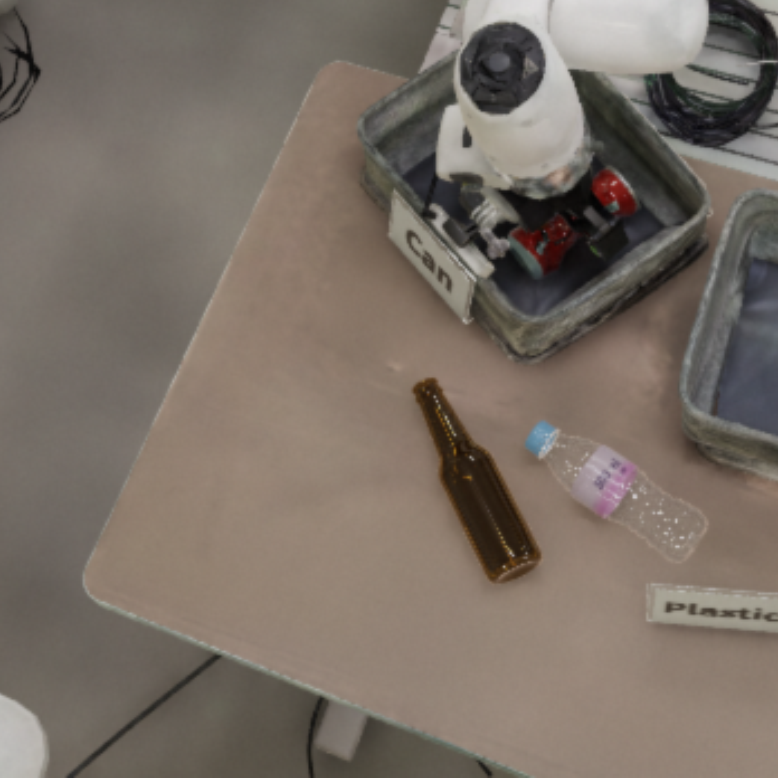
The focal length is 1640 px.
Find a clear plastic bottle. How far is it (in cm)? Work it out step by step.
Position in the image: (660, 517)
Opposite edges: (545, 442), (697, 543)
Apparent size = √((697 − 545)² + (543 − 442)²) = 182 px
Real size ≈ 15.4 cm
Depth = focal length × real size ÷ apparent size = 1640 × 15.4 ÷ 182 = 138.8 cm
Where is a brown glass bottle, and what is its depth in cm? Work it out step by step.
Position in the image: (472, 488)
Opposite edges: (422, 380), (520, 576)
Apparent size = √((520 − 422)² + (576 − 380)²) = 219 px
Real size ≈ 19.5 cm
Depth = focal length × real size ÷ apparent size = 1640 × 19.5 ÷ 219 = 146.0 cm
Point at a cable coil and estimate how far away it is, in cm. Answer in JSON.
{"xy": [712, 133], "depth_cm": 173.1}
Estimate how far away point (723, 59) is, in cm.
179.8
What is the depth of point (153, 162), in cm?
270.3
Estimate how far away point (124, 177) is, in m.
2.699
